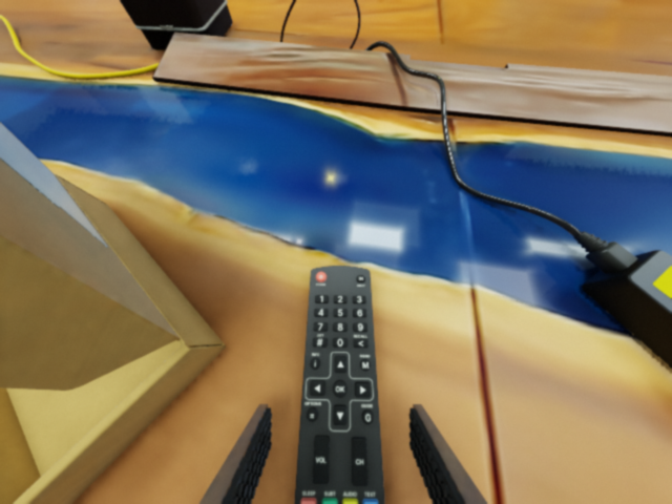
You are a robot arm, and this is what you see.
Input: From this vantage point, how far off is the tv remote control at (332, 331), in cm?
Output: Approx. 13.8 centimetres
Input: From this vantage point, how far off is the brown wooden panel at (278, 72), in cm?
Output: Approx. 28.6 centimetres
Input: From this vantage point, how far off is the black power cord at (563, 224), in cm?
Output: Approx. 17.3 centimetres
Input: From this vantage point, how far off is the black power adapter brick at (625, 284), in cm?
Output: Approx. 14.2 centimetres
